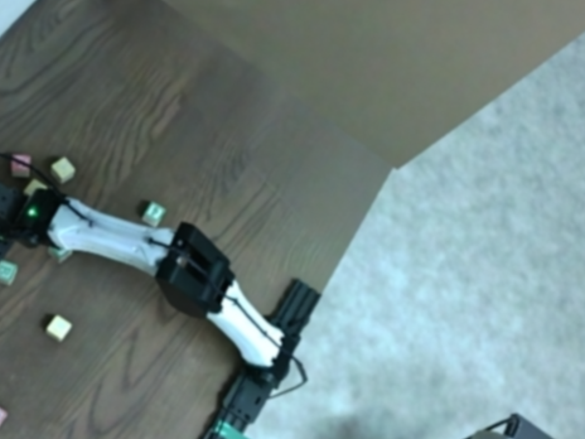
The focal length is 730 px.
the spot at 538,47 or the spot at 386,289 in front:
the spot at 538,47
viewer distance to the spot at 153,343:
1.33 m
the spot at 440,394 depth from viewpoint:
2.37 m
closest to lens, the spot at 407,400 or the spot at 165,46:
the spot at 165,46
